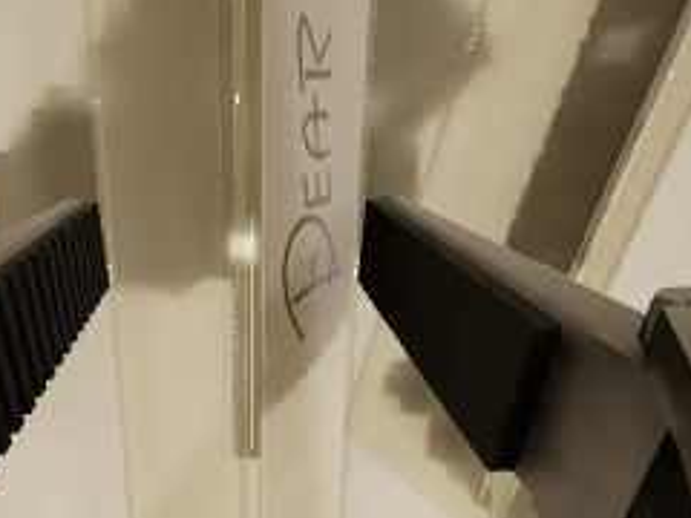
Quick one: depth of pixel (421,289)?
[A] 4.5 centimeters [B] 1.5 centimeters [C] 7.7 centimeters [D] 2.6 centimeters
C
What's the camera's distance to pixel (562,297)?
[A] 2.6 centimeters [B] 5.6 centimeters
B
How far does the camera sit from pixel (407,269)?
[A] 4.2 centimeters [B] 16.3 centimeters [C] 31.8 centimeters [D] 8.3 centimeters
D
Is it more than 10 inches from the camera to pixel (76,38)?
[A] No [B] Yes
A
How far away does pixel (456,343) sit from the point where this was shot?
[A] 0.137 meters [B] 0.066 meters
B
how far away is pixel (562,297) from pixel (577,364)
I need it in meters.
0.009 meters
